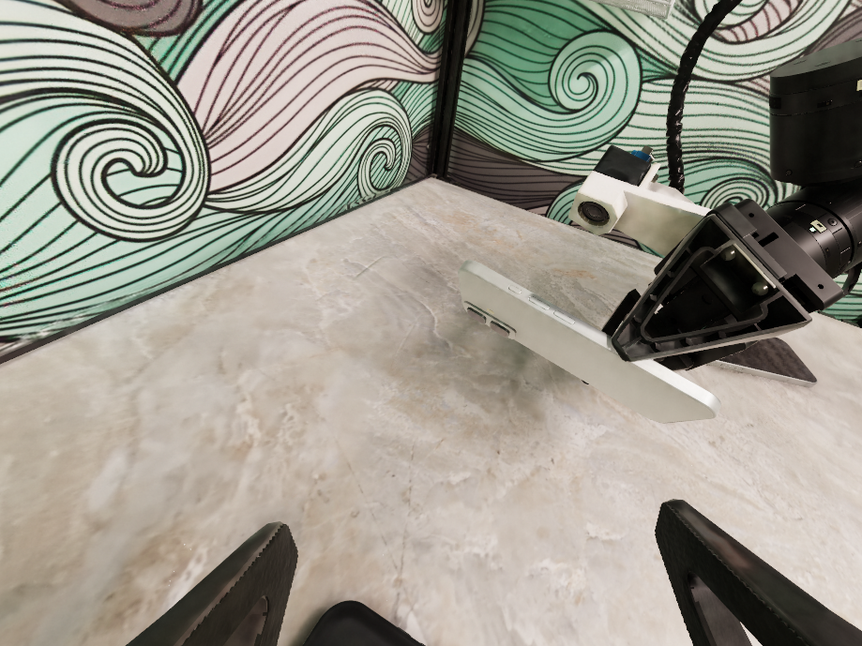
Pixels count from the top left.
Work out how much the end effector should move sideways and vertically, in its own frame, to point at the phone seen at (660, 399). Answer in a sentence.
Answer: It's 101 mm to the right and 37 mm down in the gripper's frame.
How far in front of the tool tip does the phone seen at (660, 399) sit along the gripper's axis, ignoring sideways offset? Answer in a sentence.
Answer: Along the tool axis, the phone seen at (660, 399) sits beyond the tool tip by 96 mm.
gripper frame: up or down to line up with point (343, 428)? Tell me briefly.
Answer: Move down.
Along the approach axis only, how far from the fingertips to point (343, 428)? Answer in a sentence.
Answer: Point (343, 428) lies ahead of the gripper tips, along the gripper axis, by 136 mm.
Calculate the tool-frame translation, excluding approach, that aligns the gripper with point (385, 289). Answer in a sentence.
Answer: Move the gripper 79 mm to the left and 48 mm down.
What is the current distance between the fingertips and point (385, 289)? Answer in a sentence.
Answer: The gap from the gripper tips to point (385, 289) is around 310 mm.
